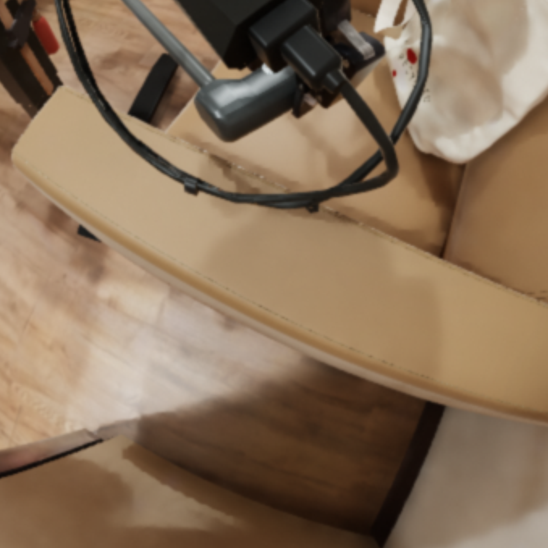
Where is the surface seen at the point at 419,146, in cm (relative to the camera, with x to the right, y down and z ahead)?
(22.7, -19.3, 54.0)

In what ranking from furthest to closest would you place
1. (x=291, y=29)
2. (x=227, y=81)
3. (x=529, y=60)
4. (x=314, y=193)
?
(x=529, y=60) > (x=227, y=81) > (x=314, y=193) > (x=291, y=29)

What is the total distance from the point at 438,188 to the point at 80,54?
541 mm

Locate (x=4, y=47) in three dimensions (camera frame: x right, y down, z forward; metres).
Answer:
(-0.446, -0.318, 0.427)

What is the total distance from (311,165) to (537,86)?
340 mm

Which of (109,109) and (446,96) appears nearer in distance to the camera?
(109,109)

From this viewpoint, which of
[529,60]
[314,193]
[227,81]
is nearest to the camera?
[314,193]

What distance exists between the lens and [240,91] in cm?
25.1

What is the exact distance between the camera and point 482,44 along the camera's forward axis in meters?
0.361

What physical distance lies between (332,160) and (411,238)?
170 mm

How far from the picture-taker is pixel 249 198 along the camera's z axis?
0.667ft

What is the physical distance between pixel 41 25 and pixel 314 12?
60.0 cm

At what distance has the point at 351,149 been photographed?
55.7cm

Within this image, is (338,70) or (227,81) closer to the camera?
(338,70)

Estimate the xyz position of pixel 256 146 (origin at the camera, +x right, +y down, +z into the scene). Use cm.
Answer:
(-2.9, -19.1, 55.6)

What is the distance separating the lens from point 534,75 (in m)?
0.325

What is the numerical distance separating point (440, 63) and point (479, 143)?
13.2cm

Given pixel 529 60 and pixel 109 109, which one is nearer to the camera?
pixel 109 109

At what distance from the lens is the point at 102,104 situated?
203mm

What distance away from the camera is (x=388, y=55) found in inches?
22.01

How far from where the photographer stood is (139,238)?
0.294 meters

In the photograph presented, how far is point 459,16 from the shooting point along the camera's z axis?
0.374 meters

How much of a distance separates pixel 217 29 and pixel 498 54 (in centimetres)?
40.9
